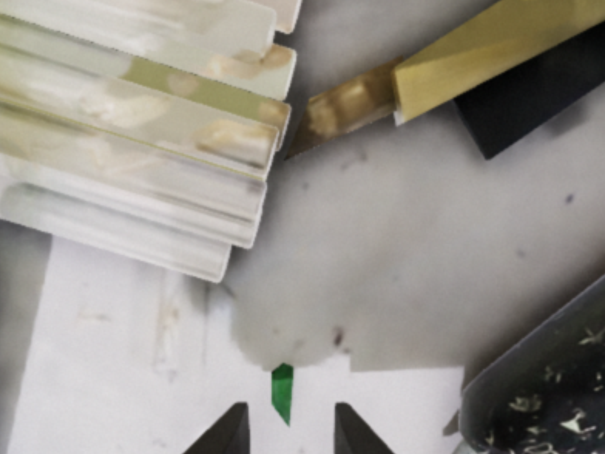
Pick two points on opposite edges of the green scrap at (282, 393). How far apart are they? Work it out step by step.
True size ≈ 1.7 cm
Edges: (282, 362), (282, 420)
Size in the image = 420 - 362 = 58 px
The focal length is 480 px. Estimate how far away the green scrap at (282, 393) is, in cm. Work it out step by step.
Depth = focal length · true size / size in the image = 480 · 1.7 / 58 = 14.1 cm
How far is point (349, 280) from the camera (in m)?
0.126
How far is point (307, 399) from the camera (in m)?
0.136
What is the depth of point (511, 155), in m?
0.117
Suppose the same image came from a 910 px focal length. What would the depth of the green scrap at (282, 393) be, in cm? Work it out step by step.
Depth = focal length · true size / size in the image = 910 · 1.7 / 58 = 26.7 cm
